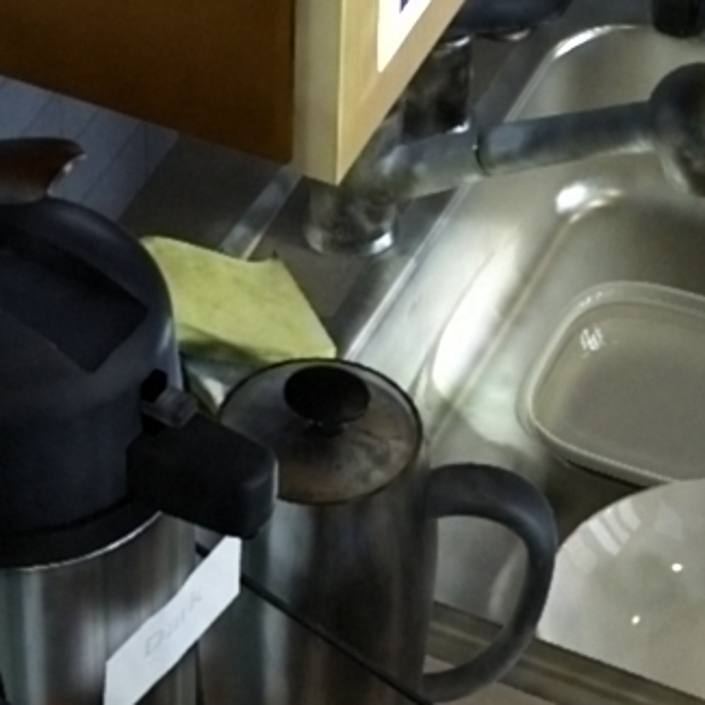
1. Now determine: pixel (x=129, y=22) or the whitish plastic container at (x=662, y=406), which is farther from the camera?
The whitish plastic container at (x=662, y=406)
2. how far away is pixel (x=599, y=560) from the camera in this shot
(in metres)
Around 2.02 meters
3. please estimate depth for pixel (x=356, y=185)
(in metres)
Around 2.01 meters
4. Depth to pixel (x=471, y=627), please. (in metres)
Around 1.85 meters
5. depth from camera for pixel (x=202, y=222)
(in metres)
Around 2.06 meters
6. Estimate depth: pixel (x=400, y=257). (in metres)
Around 2.05 meters
